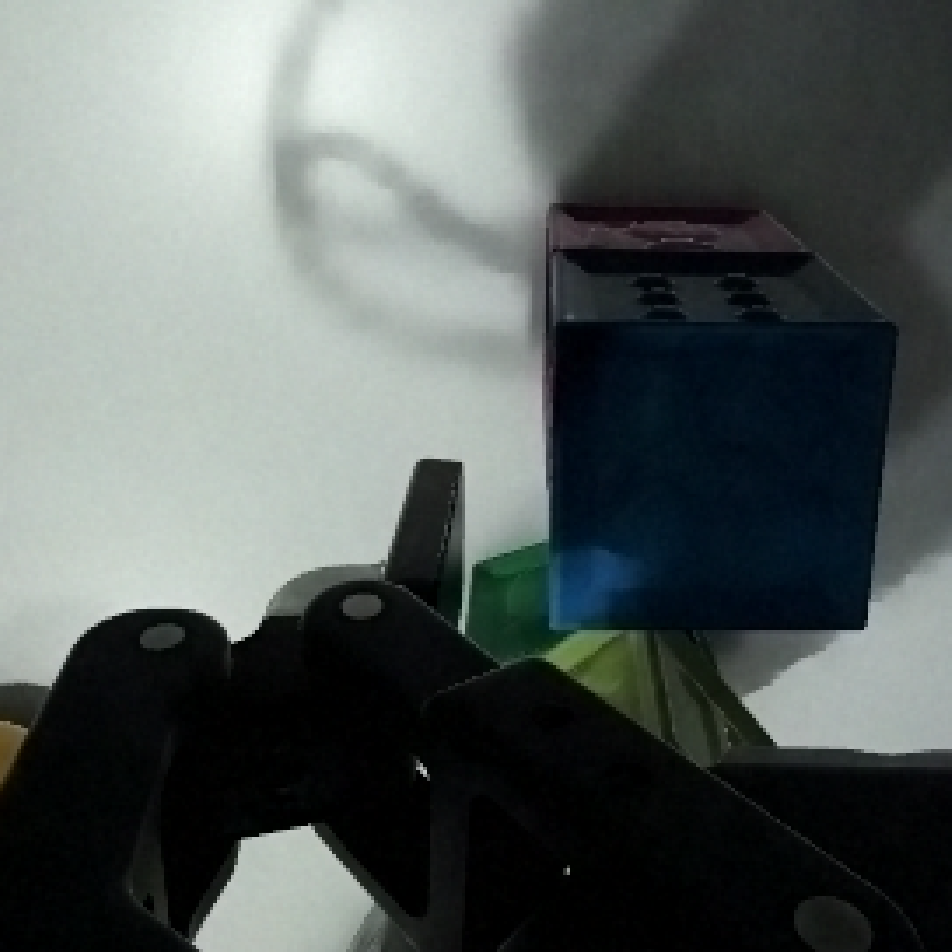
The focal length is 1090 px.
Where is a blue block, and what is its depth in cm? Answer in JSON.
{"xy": [747, 400], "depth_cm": 17.3}
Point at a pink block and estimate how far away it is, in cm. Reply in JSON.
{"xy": [656, 229], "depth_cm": 24.7}
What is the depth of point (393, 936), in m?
0.30
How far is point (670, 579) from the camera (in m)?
0.18
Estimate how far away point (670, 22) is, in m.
0.26
